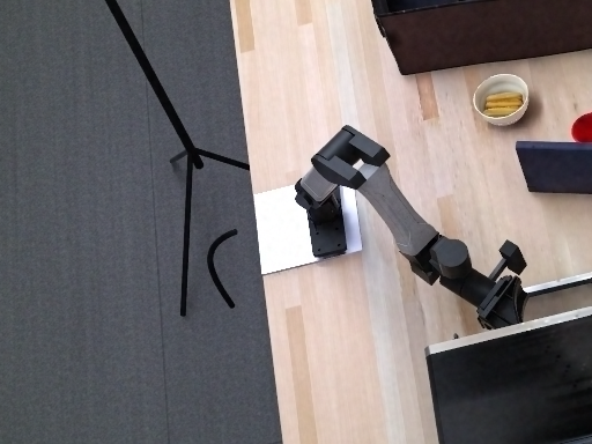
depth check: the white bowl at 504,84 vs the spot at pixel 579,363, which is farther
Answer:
white bowl at 504,84
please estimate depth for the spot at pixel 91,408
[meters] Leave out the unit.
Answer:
5.05
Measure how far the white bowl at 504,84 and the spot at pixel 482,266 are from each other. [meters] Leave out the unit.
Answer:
0.42
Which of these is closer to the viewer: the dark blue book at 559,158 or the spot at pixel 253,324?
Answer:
dark blue book at 559,158
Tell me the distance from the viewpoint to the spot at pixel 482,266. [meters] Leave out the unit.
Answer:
4.01
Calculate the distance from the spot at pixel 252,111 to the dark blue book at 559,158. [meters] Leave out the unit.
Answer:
0.74
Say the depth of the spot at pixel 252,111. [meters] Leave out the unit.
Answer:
4.39
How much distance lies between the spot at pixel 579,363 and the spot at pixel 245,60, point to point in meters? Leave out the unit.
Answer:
1.23
